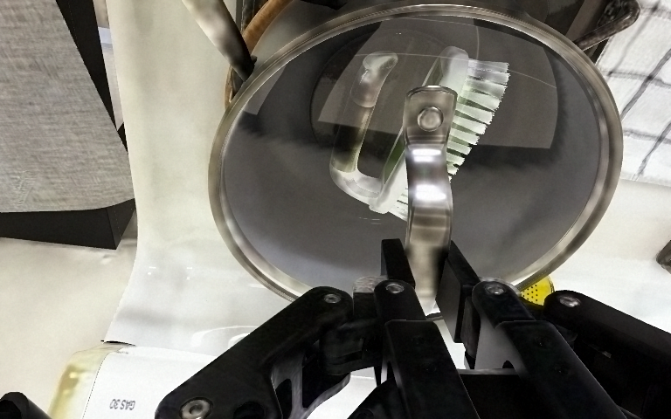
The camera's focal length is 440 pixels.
how much up/down does the arm need to go, in the tool frame, to face the grate at x=605, y=25 straight on
(in centimetres)
Answer: Should be 9.1 cm up.
How far across, left or right, is the grate at x=605, y=25 from the jaws (centimetres)?
Answer: Best guess: 11.3 cm to the right.
